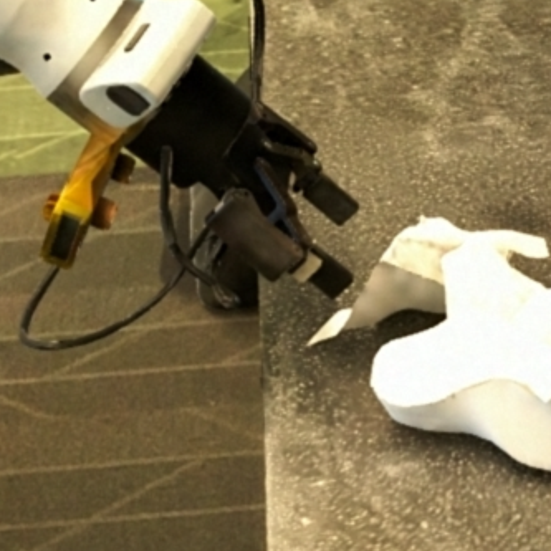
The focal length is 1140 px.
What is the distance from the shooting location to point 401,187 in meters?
0.936

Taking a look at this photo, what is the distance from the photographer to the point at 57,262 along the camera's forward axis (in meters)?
0.723

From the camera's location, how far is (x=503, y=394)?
0.688 metres

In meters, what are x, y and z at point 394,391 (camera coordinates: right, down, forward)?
(0.076, 0.073, 0.721)

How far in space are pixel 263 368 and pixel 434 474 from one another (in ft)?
0.491

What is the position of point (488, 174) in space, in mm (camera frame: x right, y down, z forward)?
(175, -83, 939)

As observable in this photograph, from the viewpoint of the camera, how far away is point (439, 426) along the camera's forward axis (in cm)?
72.6

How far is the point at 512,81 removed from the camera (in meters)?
1.032

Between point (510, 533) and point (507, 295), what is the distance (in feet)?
0.510

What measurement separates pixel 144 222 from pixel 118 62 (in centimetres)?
162.6

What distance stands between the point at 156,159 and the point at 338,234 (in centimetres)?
21.7

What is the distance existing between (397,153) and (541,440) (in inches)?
13.77

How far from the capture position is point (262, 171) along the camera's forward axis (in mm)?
737

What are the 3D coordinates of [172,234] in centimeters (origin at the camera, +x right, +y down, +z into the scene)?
(-6.2, -2.5, 70.1)

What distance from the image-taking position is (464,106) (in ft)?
3.315

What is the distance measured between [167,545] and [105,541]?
97mm

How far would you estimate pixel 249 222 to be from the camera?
2.293ft

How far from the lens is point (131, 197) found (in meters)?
2.350
